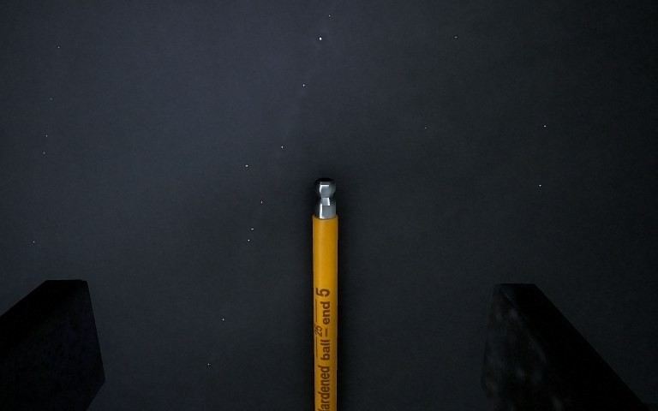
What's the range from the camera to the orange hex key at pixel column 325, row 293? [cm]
14.3 cm
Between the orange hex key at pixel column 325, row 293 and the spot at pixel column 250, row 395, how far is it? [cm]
5.5 cm
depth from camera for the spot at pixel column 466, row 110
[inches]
5.2 in
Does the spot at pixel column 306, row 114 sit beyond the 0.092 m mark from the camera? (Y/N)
Y
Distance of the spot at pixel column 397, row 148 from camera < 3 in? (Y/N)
N
